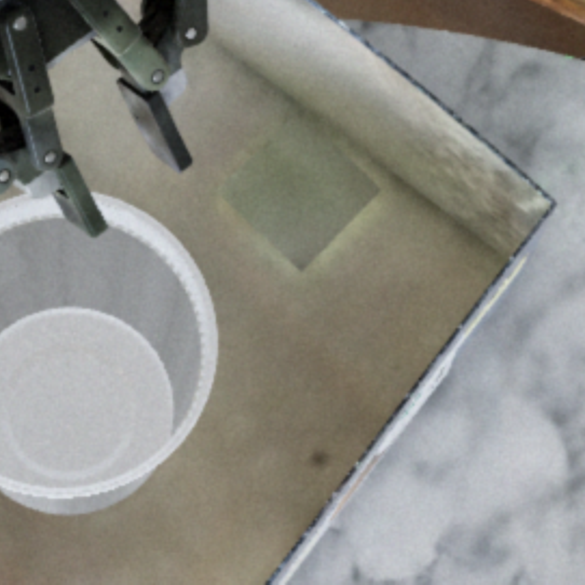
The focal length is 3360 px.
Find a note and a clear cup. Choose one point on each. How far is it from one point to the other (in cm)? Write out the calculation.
Note: pixel (307, 197), depth ≈ 139.5 cm
Clear cup: pixel (20, 398), depth ≈ 137.2 cm
Difference across the image ≈ 14.4 cm
Depth difference = 139.5 − 137.2 = 2.3 cm
Total distance = √(difference across the image² + depth difference²) = √(14.4² + 2.3²) = 14.6 cm
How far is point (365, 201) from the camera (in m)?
1.395
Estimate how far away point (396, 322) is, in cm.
138.6
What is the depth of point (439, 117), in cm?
130.2
